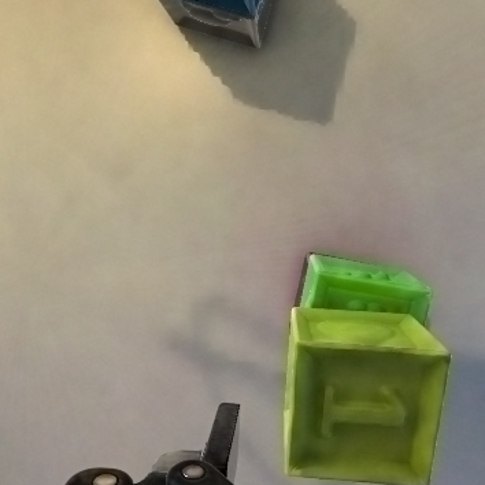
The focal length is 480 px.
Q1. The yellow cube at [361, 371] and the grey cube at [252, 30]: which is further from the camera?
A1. The grey cube, I'd say.

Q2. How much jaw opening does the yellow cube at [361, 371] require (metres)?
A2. About 0.055 m.

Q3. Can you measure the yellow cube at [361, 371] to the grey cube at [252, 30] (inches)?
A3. The distance is about 7.8 in.

